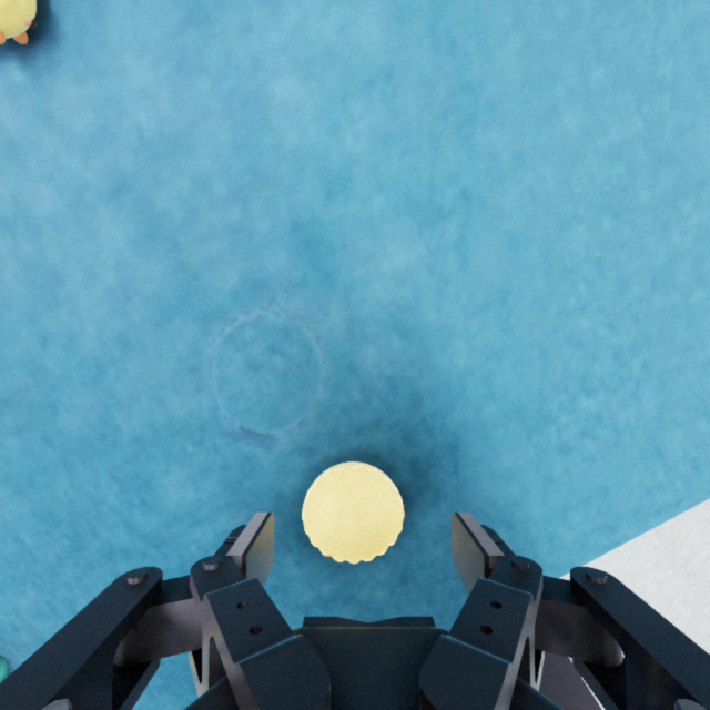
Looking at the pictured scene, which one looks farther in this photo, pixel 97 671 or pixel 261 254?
pixel 261 254

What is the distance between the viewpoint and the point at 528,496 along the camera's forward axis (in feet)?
0.62

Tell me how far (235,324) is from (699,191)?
9.37 inches

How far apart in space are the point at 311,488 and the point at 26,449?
152 mm

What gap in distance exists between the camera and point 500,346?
0.18m

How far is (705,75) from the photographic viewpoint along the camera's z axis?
16.7 cm

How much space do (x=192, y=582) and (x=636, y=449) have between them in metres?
0.21

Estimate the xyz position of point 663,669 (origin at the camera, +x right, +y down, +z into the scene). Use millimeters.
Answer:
(60, 61, 68)

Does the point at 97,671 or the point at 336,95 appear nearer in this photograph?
the point at 97,671

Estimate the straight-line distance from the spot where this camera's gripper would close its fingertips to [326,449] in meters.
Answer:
0.05

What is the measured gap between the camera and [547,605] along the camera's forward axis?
3.78 inches

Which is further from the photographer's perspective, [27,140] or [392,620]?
[27,140]

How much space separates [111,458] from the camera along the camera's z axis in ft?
0.60

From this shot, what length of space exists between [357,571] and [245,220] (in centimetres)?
19.3

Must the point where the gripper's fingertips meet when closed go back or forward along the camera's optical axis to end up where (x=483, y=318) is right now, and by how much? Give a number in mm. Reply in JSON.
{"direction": "forward", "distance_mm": 29}

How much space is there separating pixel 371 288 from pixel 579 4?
16.2 cm

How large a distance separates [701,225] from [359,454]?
0.20 m

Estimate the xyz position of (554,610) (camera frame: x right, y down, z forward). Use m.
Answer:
(0.054, 0.069, 0.096)

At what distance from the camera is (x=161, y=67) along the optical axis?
0.540 ft

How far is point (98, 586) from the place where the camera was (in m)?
0.19

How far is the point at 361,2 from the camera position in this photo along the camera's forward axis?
163mm

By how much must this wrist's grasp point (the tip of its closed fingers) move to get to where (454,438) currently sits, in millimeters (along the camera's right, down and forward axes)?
(49, -32, 35)

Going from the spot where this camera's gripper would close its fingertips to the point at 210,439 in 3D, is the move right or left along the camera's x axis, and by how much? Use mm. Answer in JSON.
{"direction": "left", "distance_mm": 79}

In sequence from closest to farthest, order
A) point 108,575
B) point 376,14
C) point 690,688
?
point 690,688 → point 376,14 → point 108,575

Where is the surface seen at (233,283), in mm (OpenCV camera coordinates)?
(-60, -36, 175)

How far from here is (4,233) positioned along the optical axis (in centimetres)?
17.2

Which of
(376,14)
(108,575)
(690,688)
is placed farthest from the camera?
(108,575)
